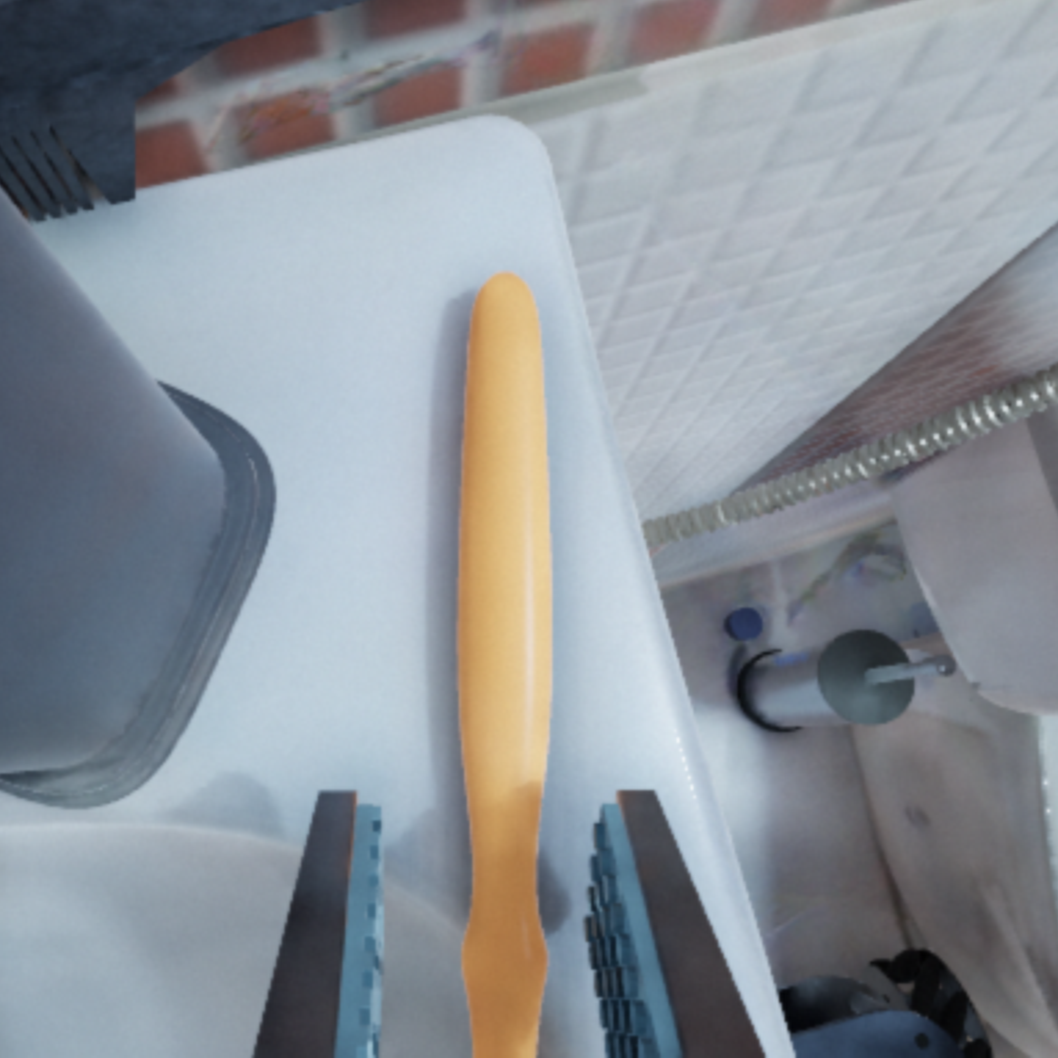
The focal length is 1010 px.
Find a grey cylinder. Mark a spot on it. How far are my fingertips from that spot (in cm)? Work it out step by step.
Where the fingertips would meet: at (485, 880), depth ≈ 12.7 cm
Grey cylinder: at (808, 672), depth ≈ 102.3 cm
Ahead = object depth - fingertip depth = 102.3 - 12.7 = 89.6 cm
Right of the fingertips ≈ 38.1 cm
Down from the fingertips ≈ 12.2 cm
Total distance = sqrt(ahead^2 + right^2 + down^2) = sqrt(89.6^2 + 38.1^2 + 12.2^2) = 98.1 cm
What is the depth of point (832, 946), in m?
1.169
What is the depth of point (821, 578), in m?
1.267
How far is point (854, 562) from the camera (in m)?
1.272
